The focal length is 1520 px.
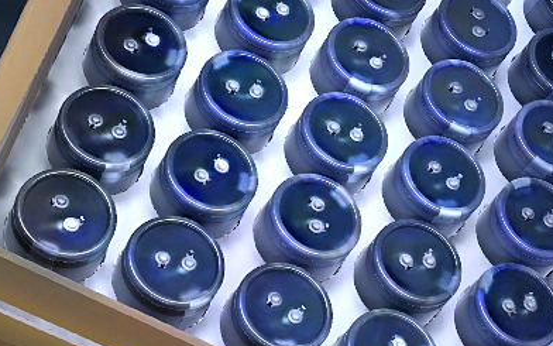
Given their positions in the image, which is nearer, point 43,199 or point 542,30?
point 43,199

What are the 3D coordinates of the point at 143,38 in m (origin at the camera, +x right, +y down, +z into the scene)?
(-0.053, -0.054, 0.607)

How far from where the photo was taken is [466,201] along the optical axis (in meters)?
0.620

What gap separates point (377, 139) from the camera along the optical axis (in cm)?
62.1

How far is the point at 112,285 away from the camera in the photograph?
567mm

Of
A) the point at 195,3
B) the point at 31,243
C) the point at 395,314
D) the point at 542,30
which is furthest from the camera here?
the point at 542,30

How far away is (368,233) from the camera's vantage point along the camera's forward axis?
0.618 m

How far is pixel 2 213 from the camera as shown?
22.33 inches

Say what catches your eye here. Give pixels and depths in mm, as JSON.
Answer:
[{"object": "dark blue cylinder", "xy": [289, 308], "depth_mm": 566}]

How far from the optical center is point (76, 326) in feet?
1.791

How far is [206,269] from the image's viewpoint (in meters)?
0.562

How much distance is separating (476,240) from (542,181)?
1.48 inches

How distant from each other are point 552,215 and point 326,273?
0.104 meters

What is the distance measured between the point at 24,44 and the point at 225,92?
0.539ft

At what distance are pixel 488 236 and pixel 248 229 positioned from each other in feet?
0.338

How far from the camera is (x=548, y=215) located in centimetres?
62.9

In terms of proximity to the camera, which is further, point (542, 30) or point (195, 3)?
point (542, 30)

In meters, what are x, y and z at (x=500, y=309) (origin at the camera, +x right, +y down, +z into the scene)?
(0.088, 0.054, 0.598)
